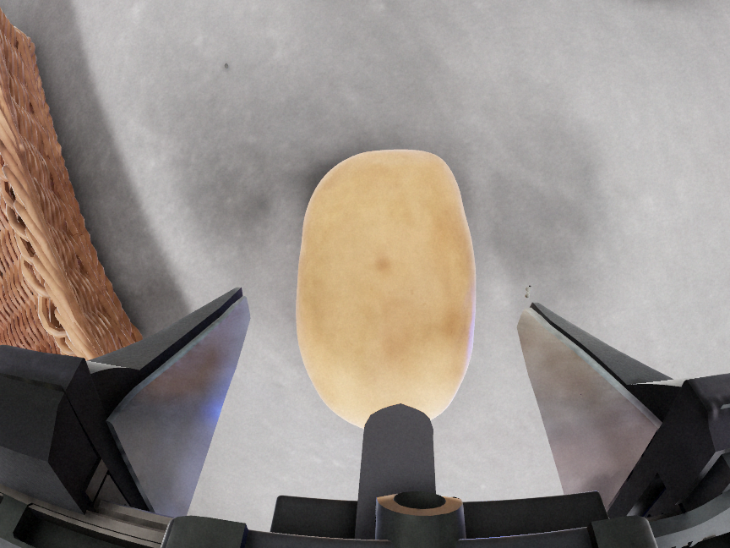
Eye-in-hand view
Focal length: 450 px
**Does the end effector need a leftward or rightward shift to align with point (289, 68)?**
Left

**How far is the fingertip position from point (142, 121)? A rough figure will do.**
Roughly 6 in

**What distance along the pointing axis separates the jaws from point (289, 68)? A rough figure will do.**
Roughly 3 in

**Need the vertical delta between the gripper's pointing axis and point (289, 68) in tool coordinates. A rough figure will do.**
Up by 3 in

